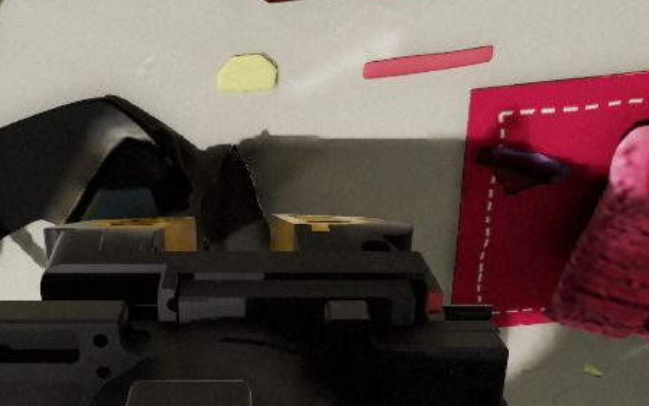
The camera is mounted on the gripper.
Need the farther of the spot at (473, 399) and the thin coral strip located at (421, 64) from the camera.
The farther one is the thin coral strip located at (421, 64).
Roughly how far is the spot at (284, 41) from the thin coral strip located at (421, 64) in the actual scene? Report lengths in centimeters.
Close to 3.6 centimeters.
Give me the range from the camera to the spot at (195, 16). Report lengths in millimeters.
I'd estimate 176 millimeters.
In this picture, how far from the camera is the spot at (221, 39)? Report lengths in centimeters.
It's 18.2 centimeters away.
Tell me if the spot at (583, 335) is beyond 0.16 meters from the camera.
Yes.
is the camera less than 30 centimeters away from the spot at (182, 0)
Yes.
